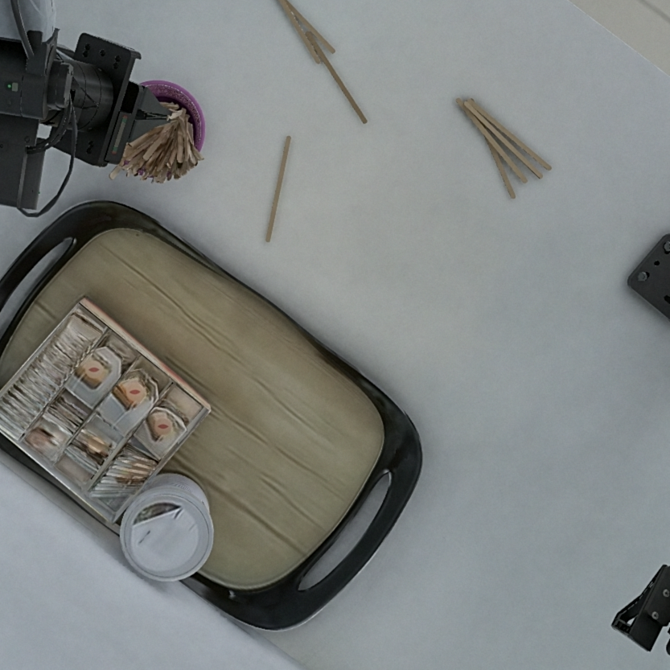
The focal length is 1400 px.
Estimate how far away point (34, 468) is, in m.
1.424
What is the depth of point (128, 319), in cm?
142.4
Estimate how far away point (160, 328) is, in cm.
142.3
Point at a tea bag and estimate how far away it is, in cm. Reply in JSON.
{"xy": [118, 417], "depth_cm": 135.8}
